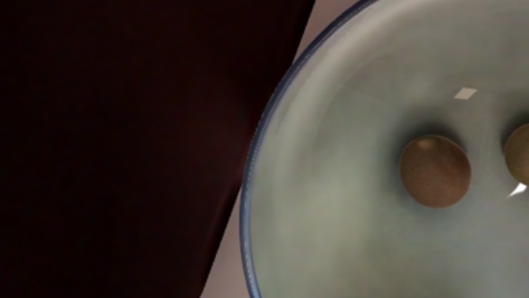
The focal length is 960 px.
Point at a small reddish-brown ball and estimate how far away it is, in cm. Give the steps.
Position in the image: (443, 168)
Opposite edges: (408, 145), (461, 198)
Size in pixels = √((461 - 408)² + (198 - 145)²) = 75 px
True size ≈ 2.2 cm
Distance = focal length × true size / size in pixels = 960 × 2.2 / 75 = 28.2 cm
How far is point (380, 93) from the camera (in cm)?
28.7
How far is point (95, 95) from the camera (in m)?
0.31
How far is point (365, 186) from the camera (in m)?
0.29
